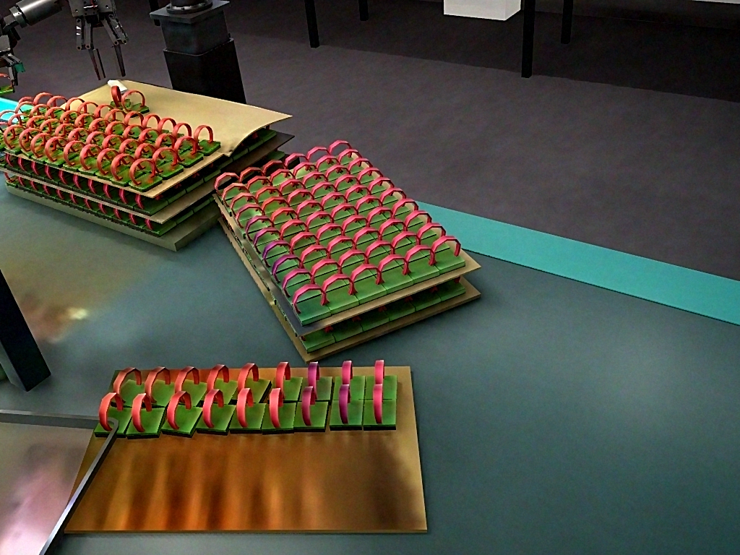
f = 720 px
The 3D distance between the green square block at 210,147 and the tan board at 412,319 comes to 21.4 inches.
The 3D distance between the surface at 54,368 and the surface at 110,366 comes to 3.4 inches.
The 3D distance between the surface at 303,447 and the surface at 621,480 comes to 15.2 inches.
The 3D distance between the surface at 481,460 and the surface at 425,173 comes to 88.6 inches.
